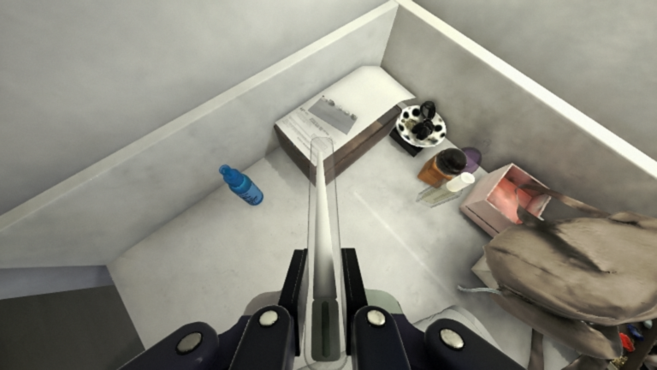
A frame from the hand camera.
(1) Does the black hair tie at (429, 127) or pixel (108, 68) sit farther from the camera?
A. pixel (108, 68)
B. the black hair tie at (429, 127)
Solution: B
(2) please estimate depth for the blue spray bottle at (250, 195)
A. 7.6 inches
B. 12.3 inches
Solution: B
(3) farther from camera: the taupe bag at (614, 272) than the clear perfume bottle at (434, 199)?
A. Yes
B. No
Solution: B
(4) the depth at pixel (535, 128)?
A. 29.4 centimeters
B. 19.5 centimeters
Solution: A
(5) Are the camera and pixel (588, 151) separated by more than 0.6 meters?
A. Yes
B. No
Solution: B
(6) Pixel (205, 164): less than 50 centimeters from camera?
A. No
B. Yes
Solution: B
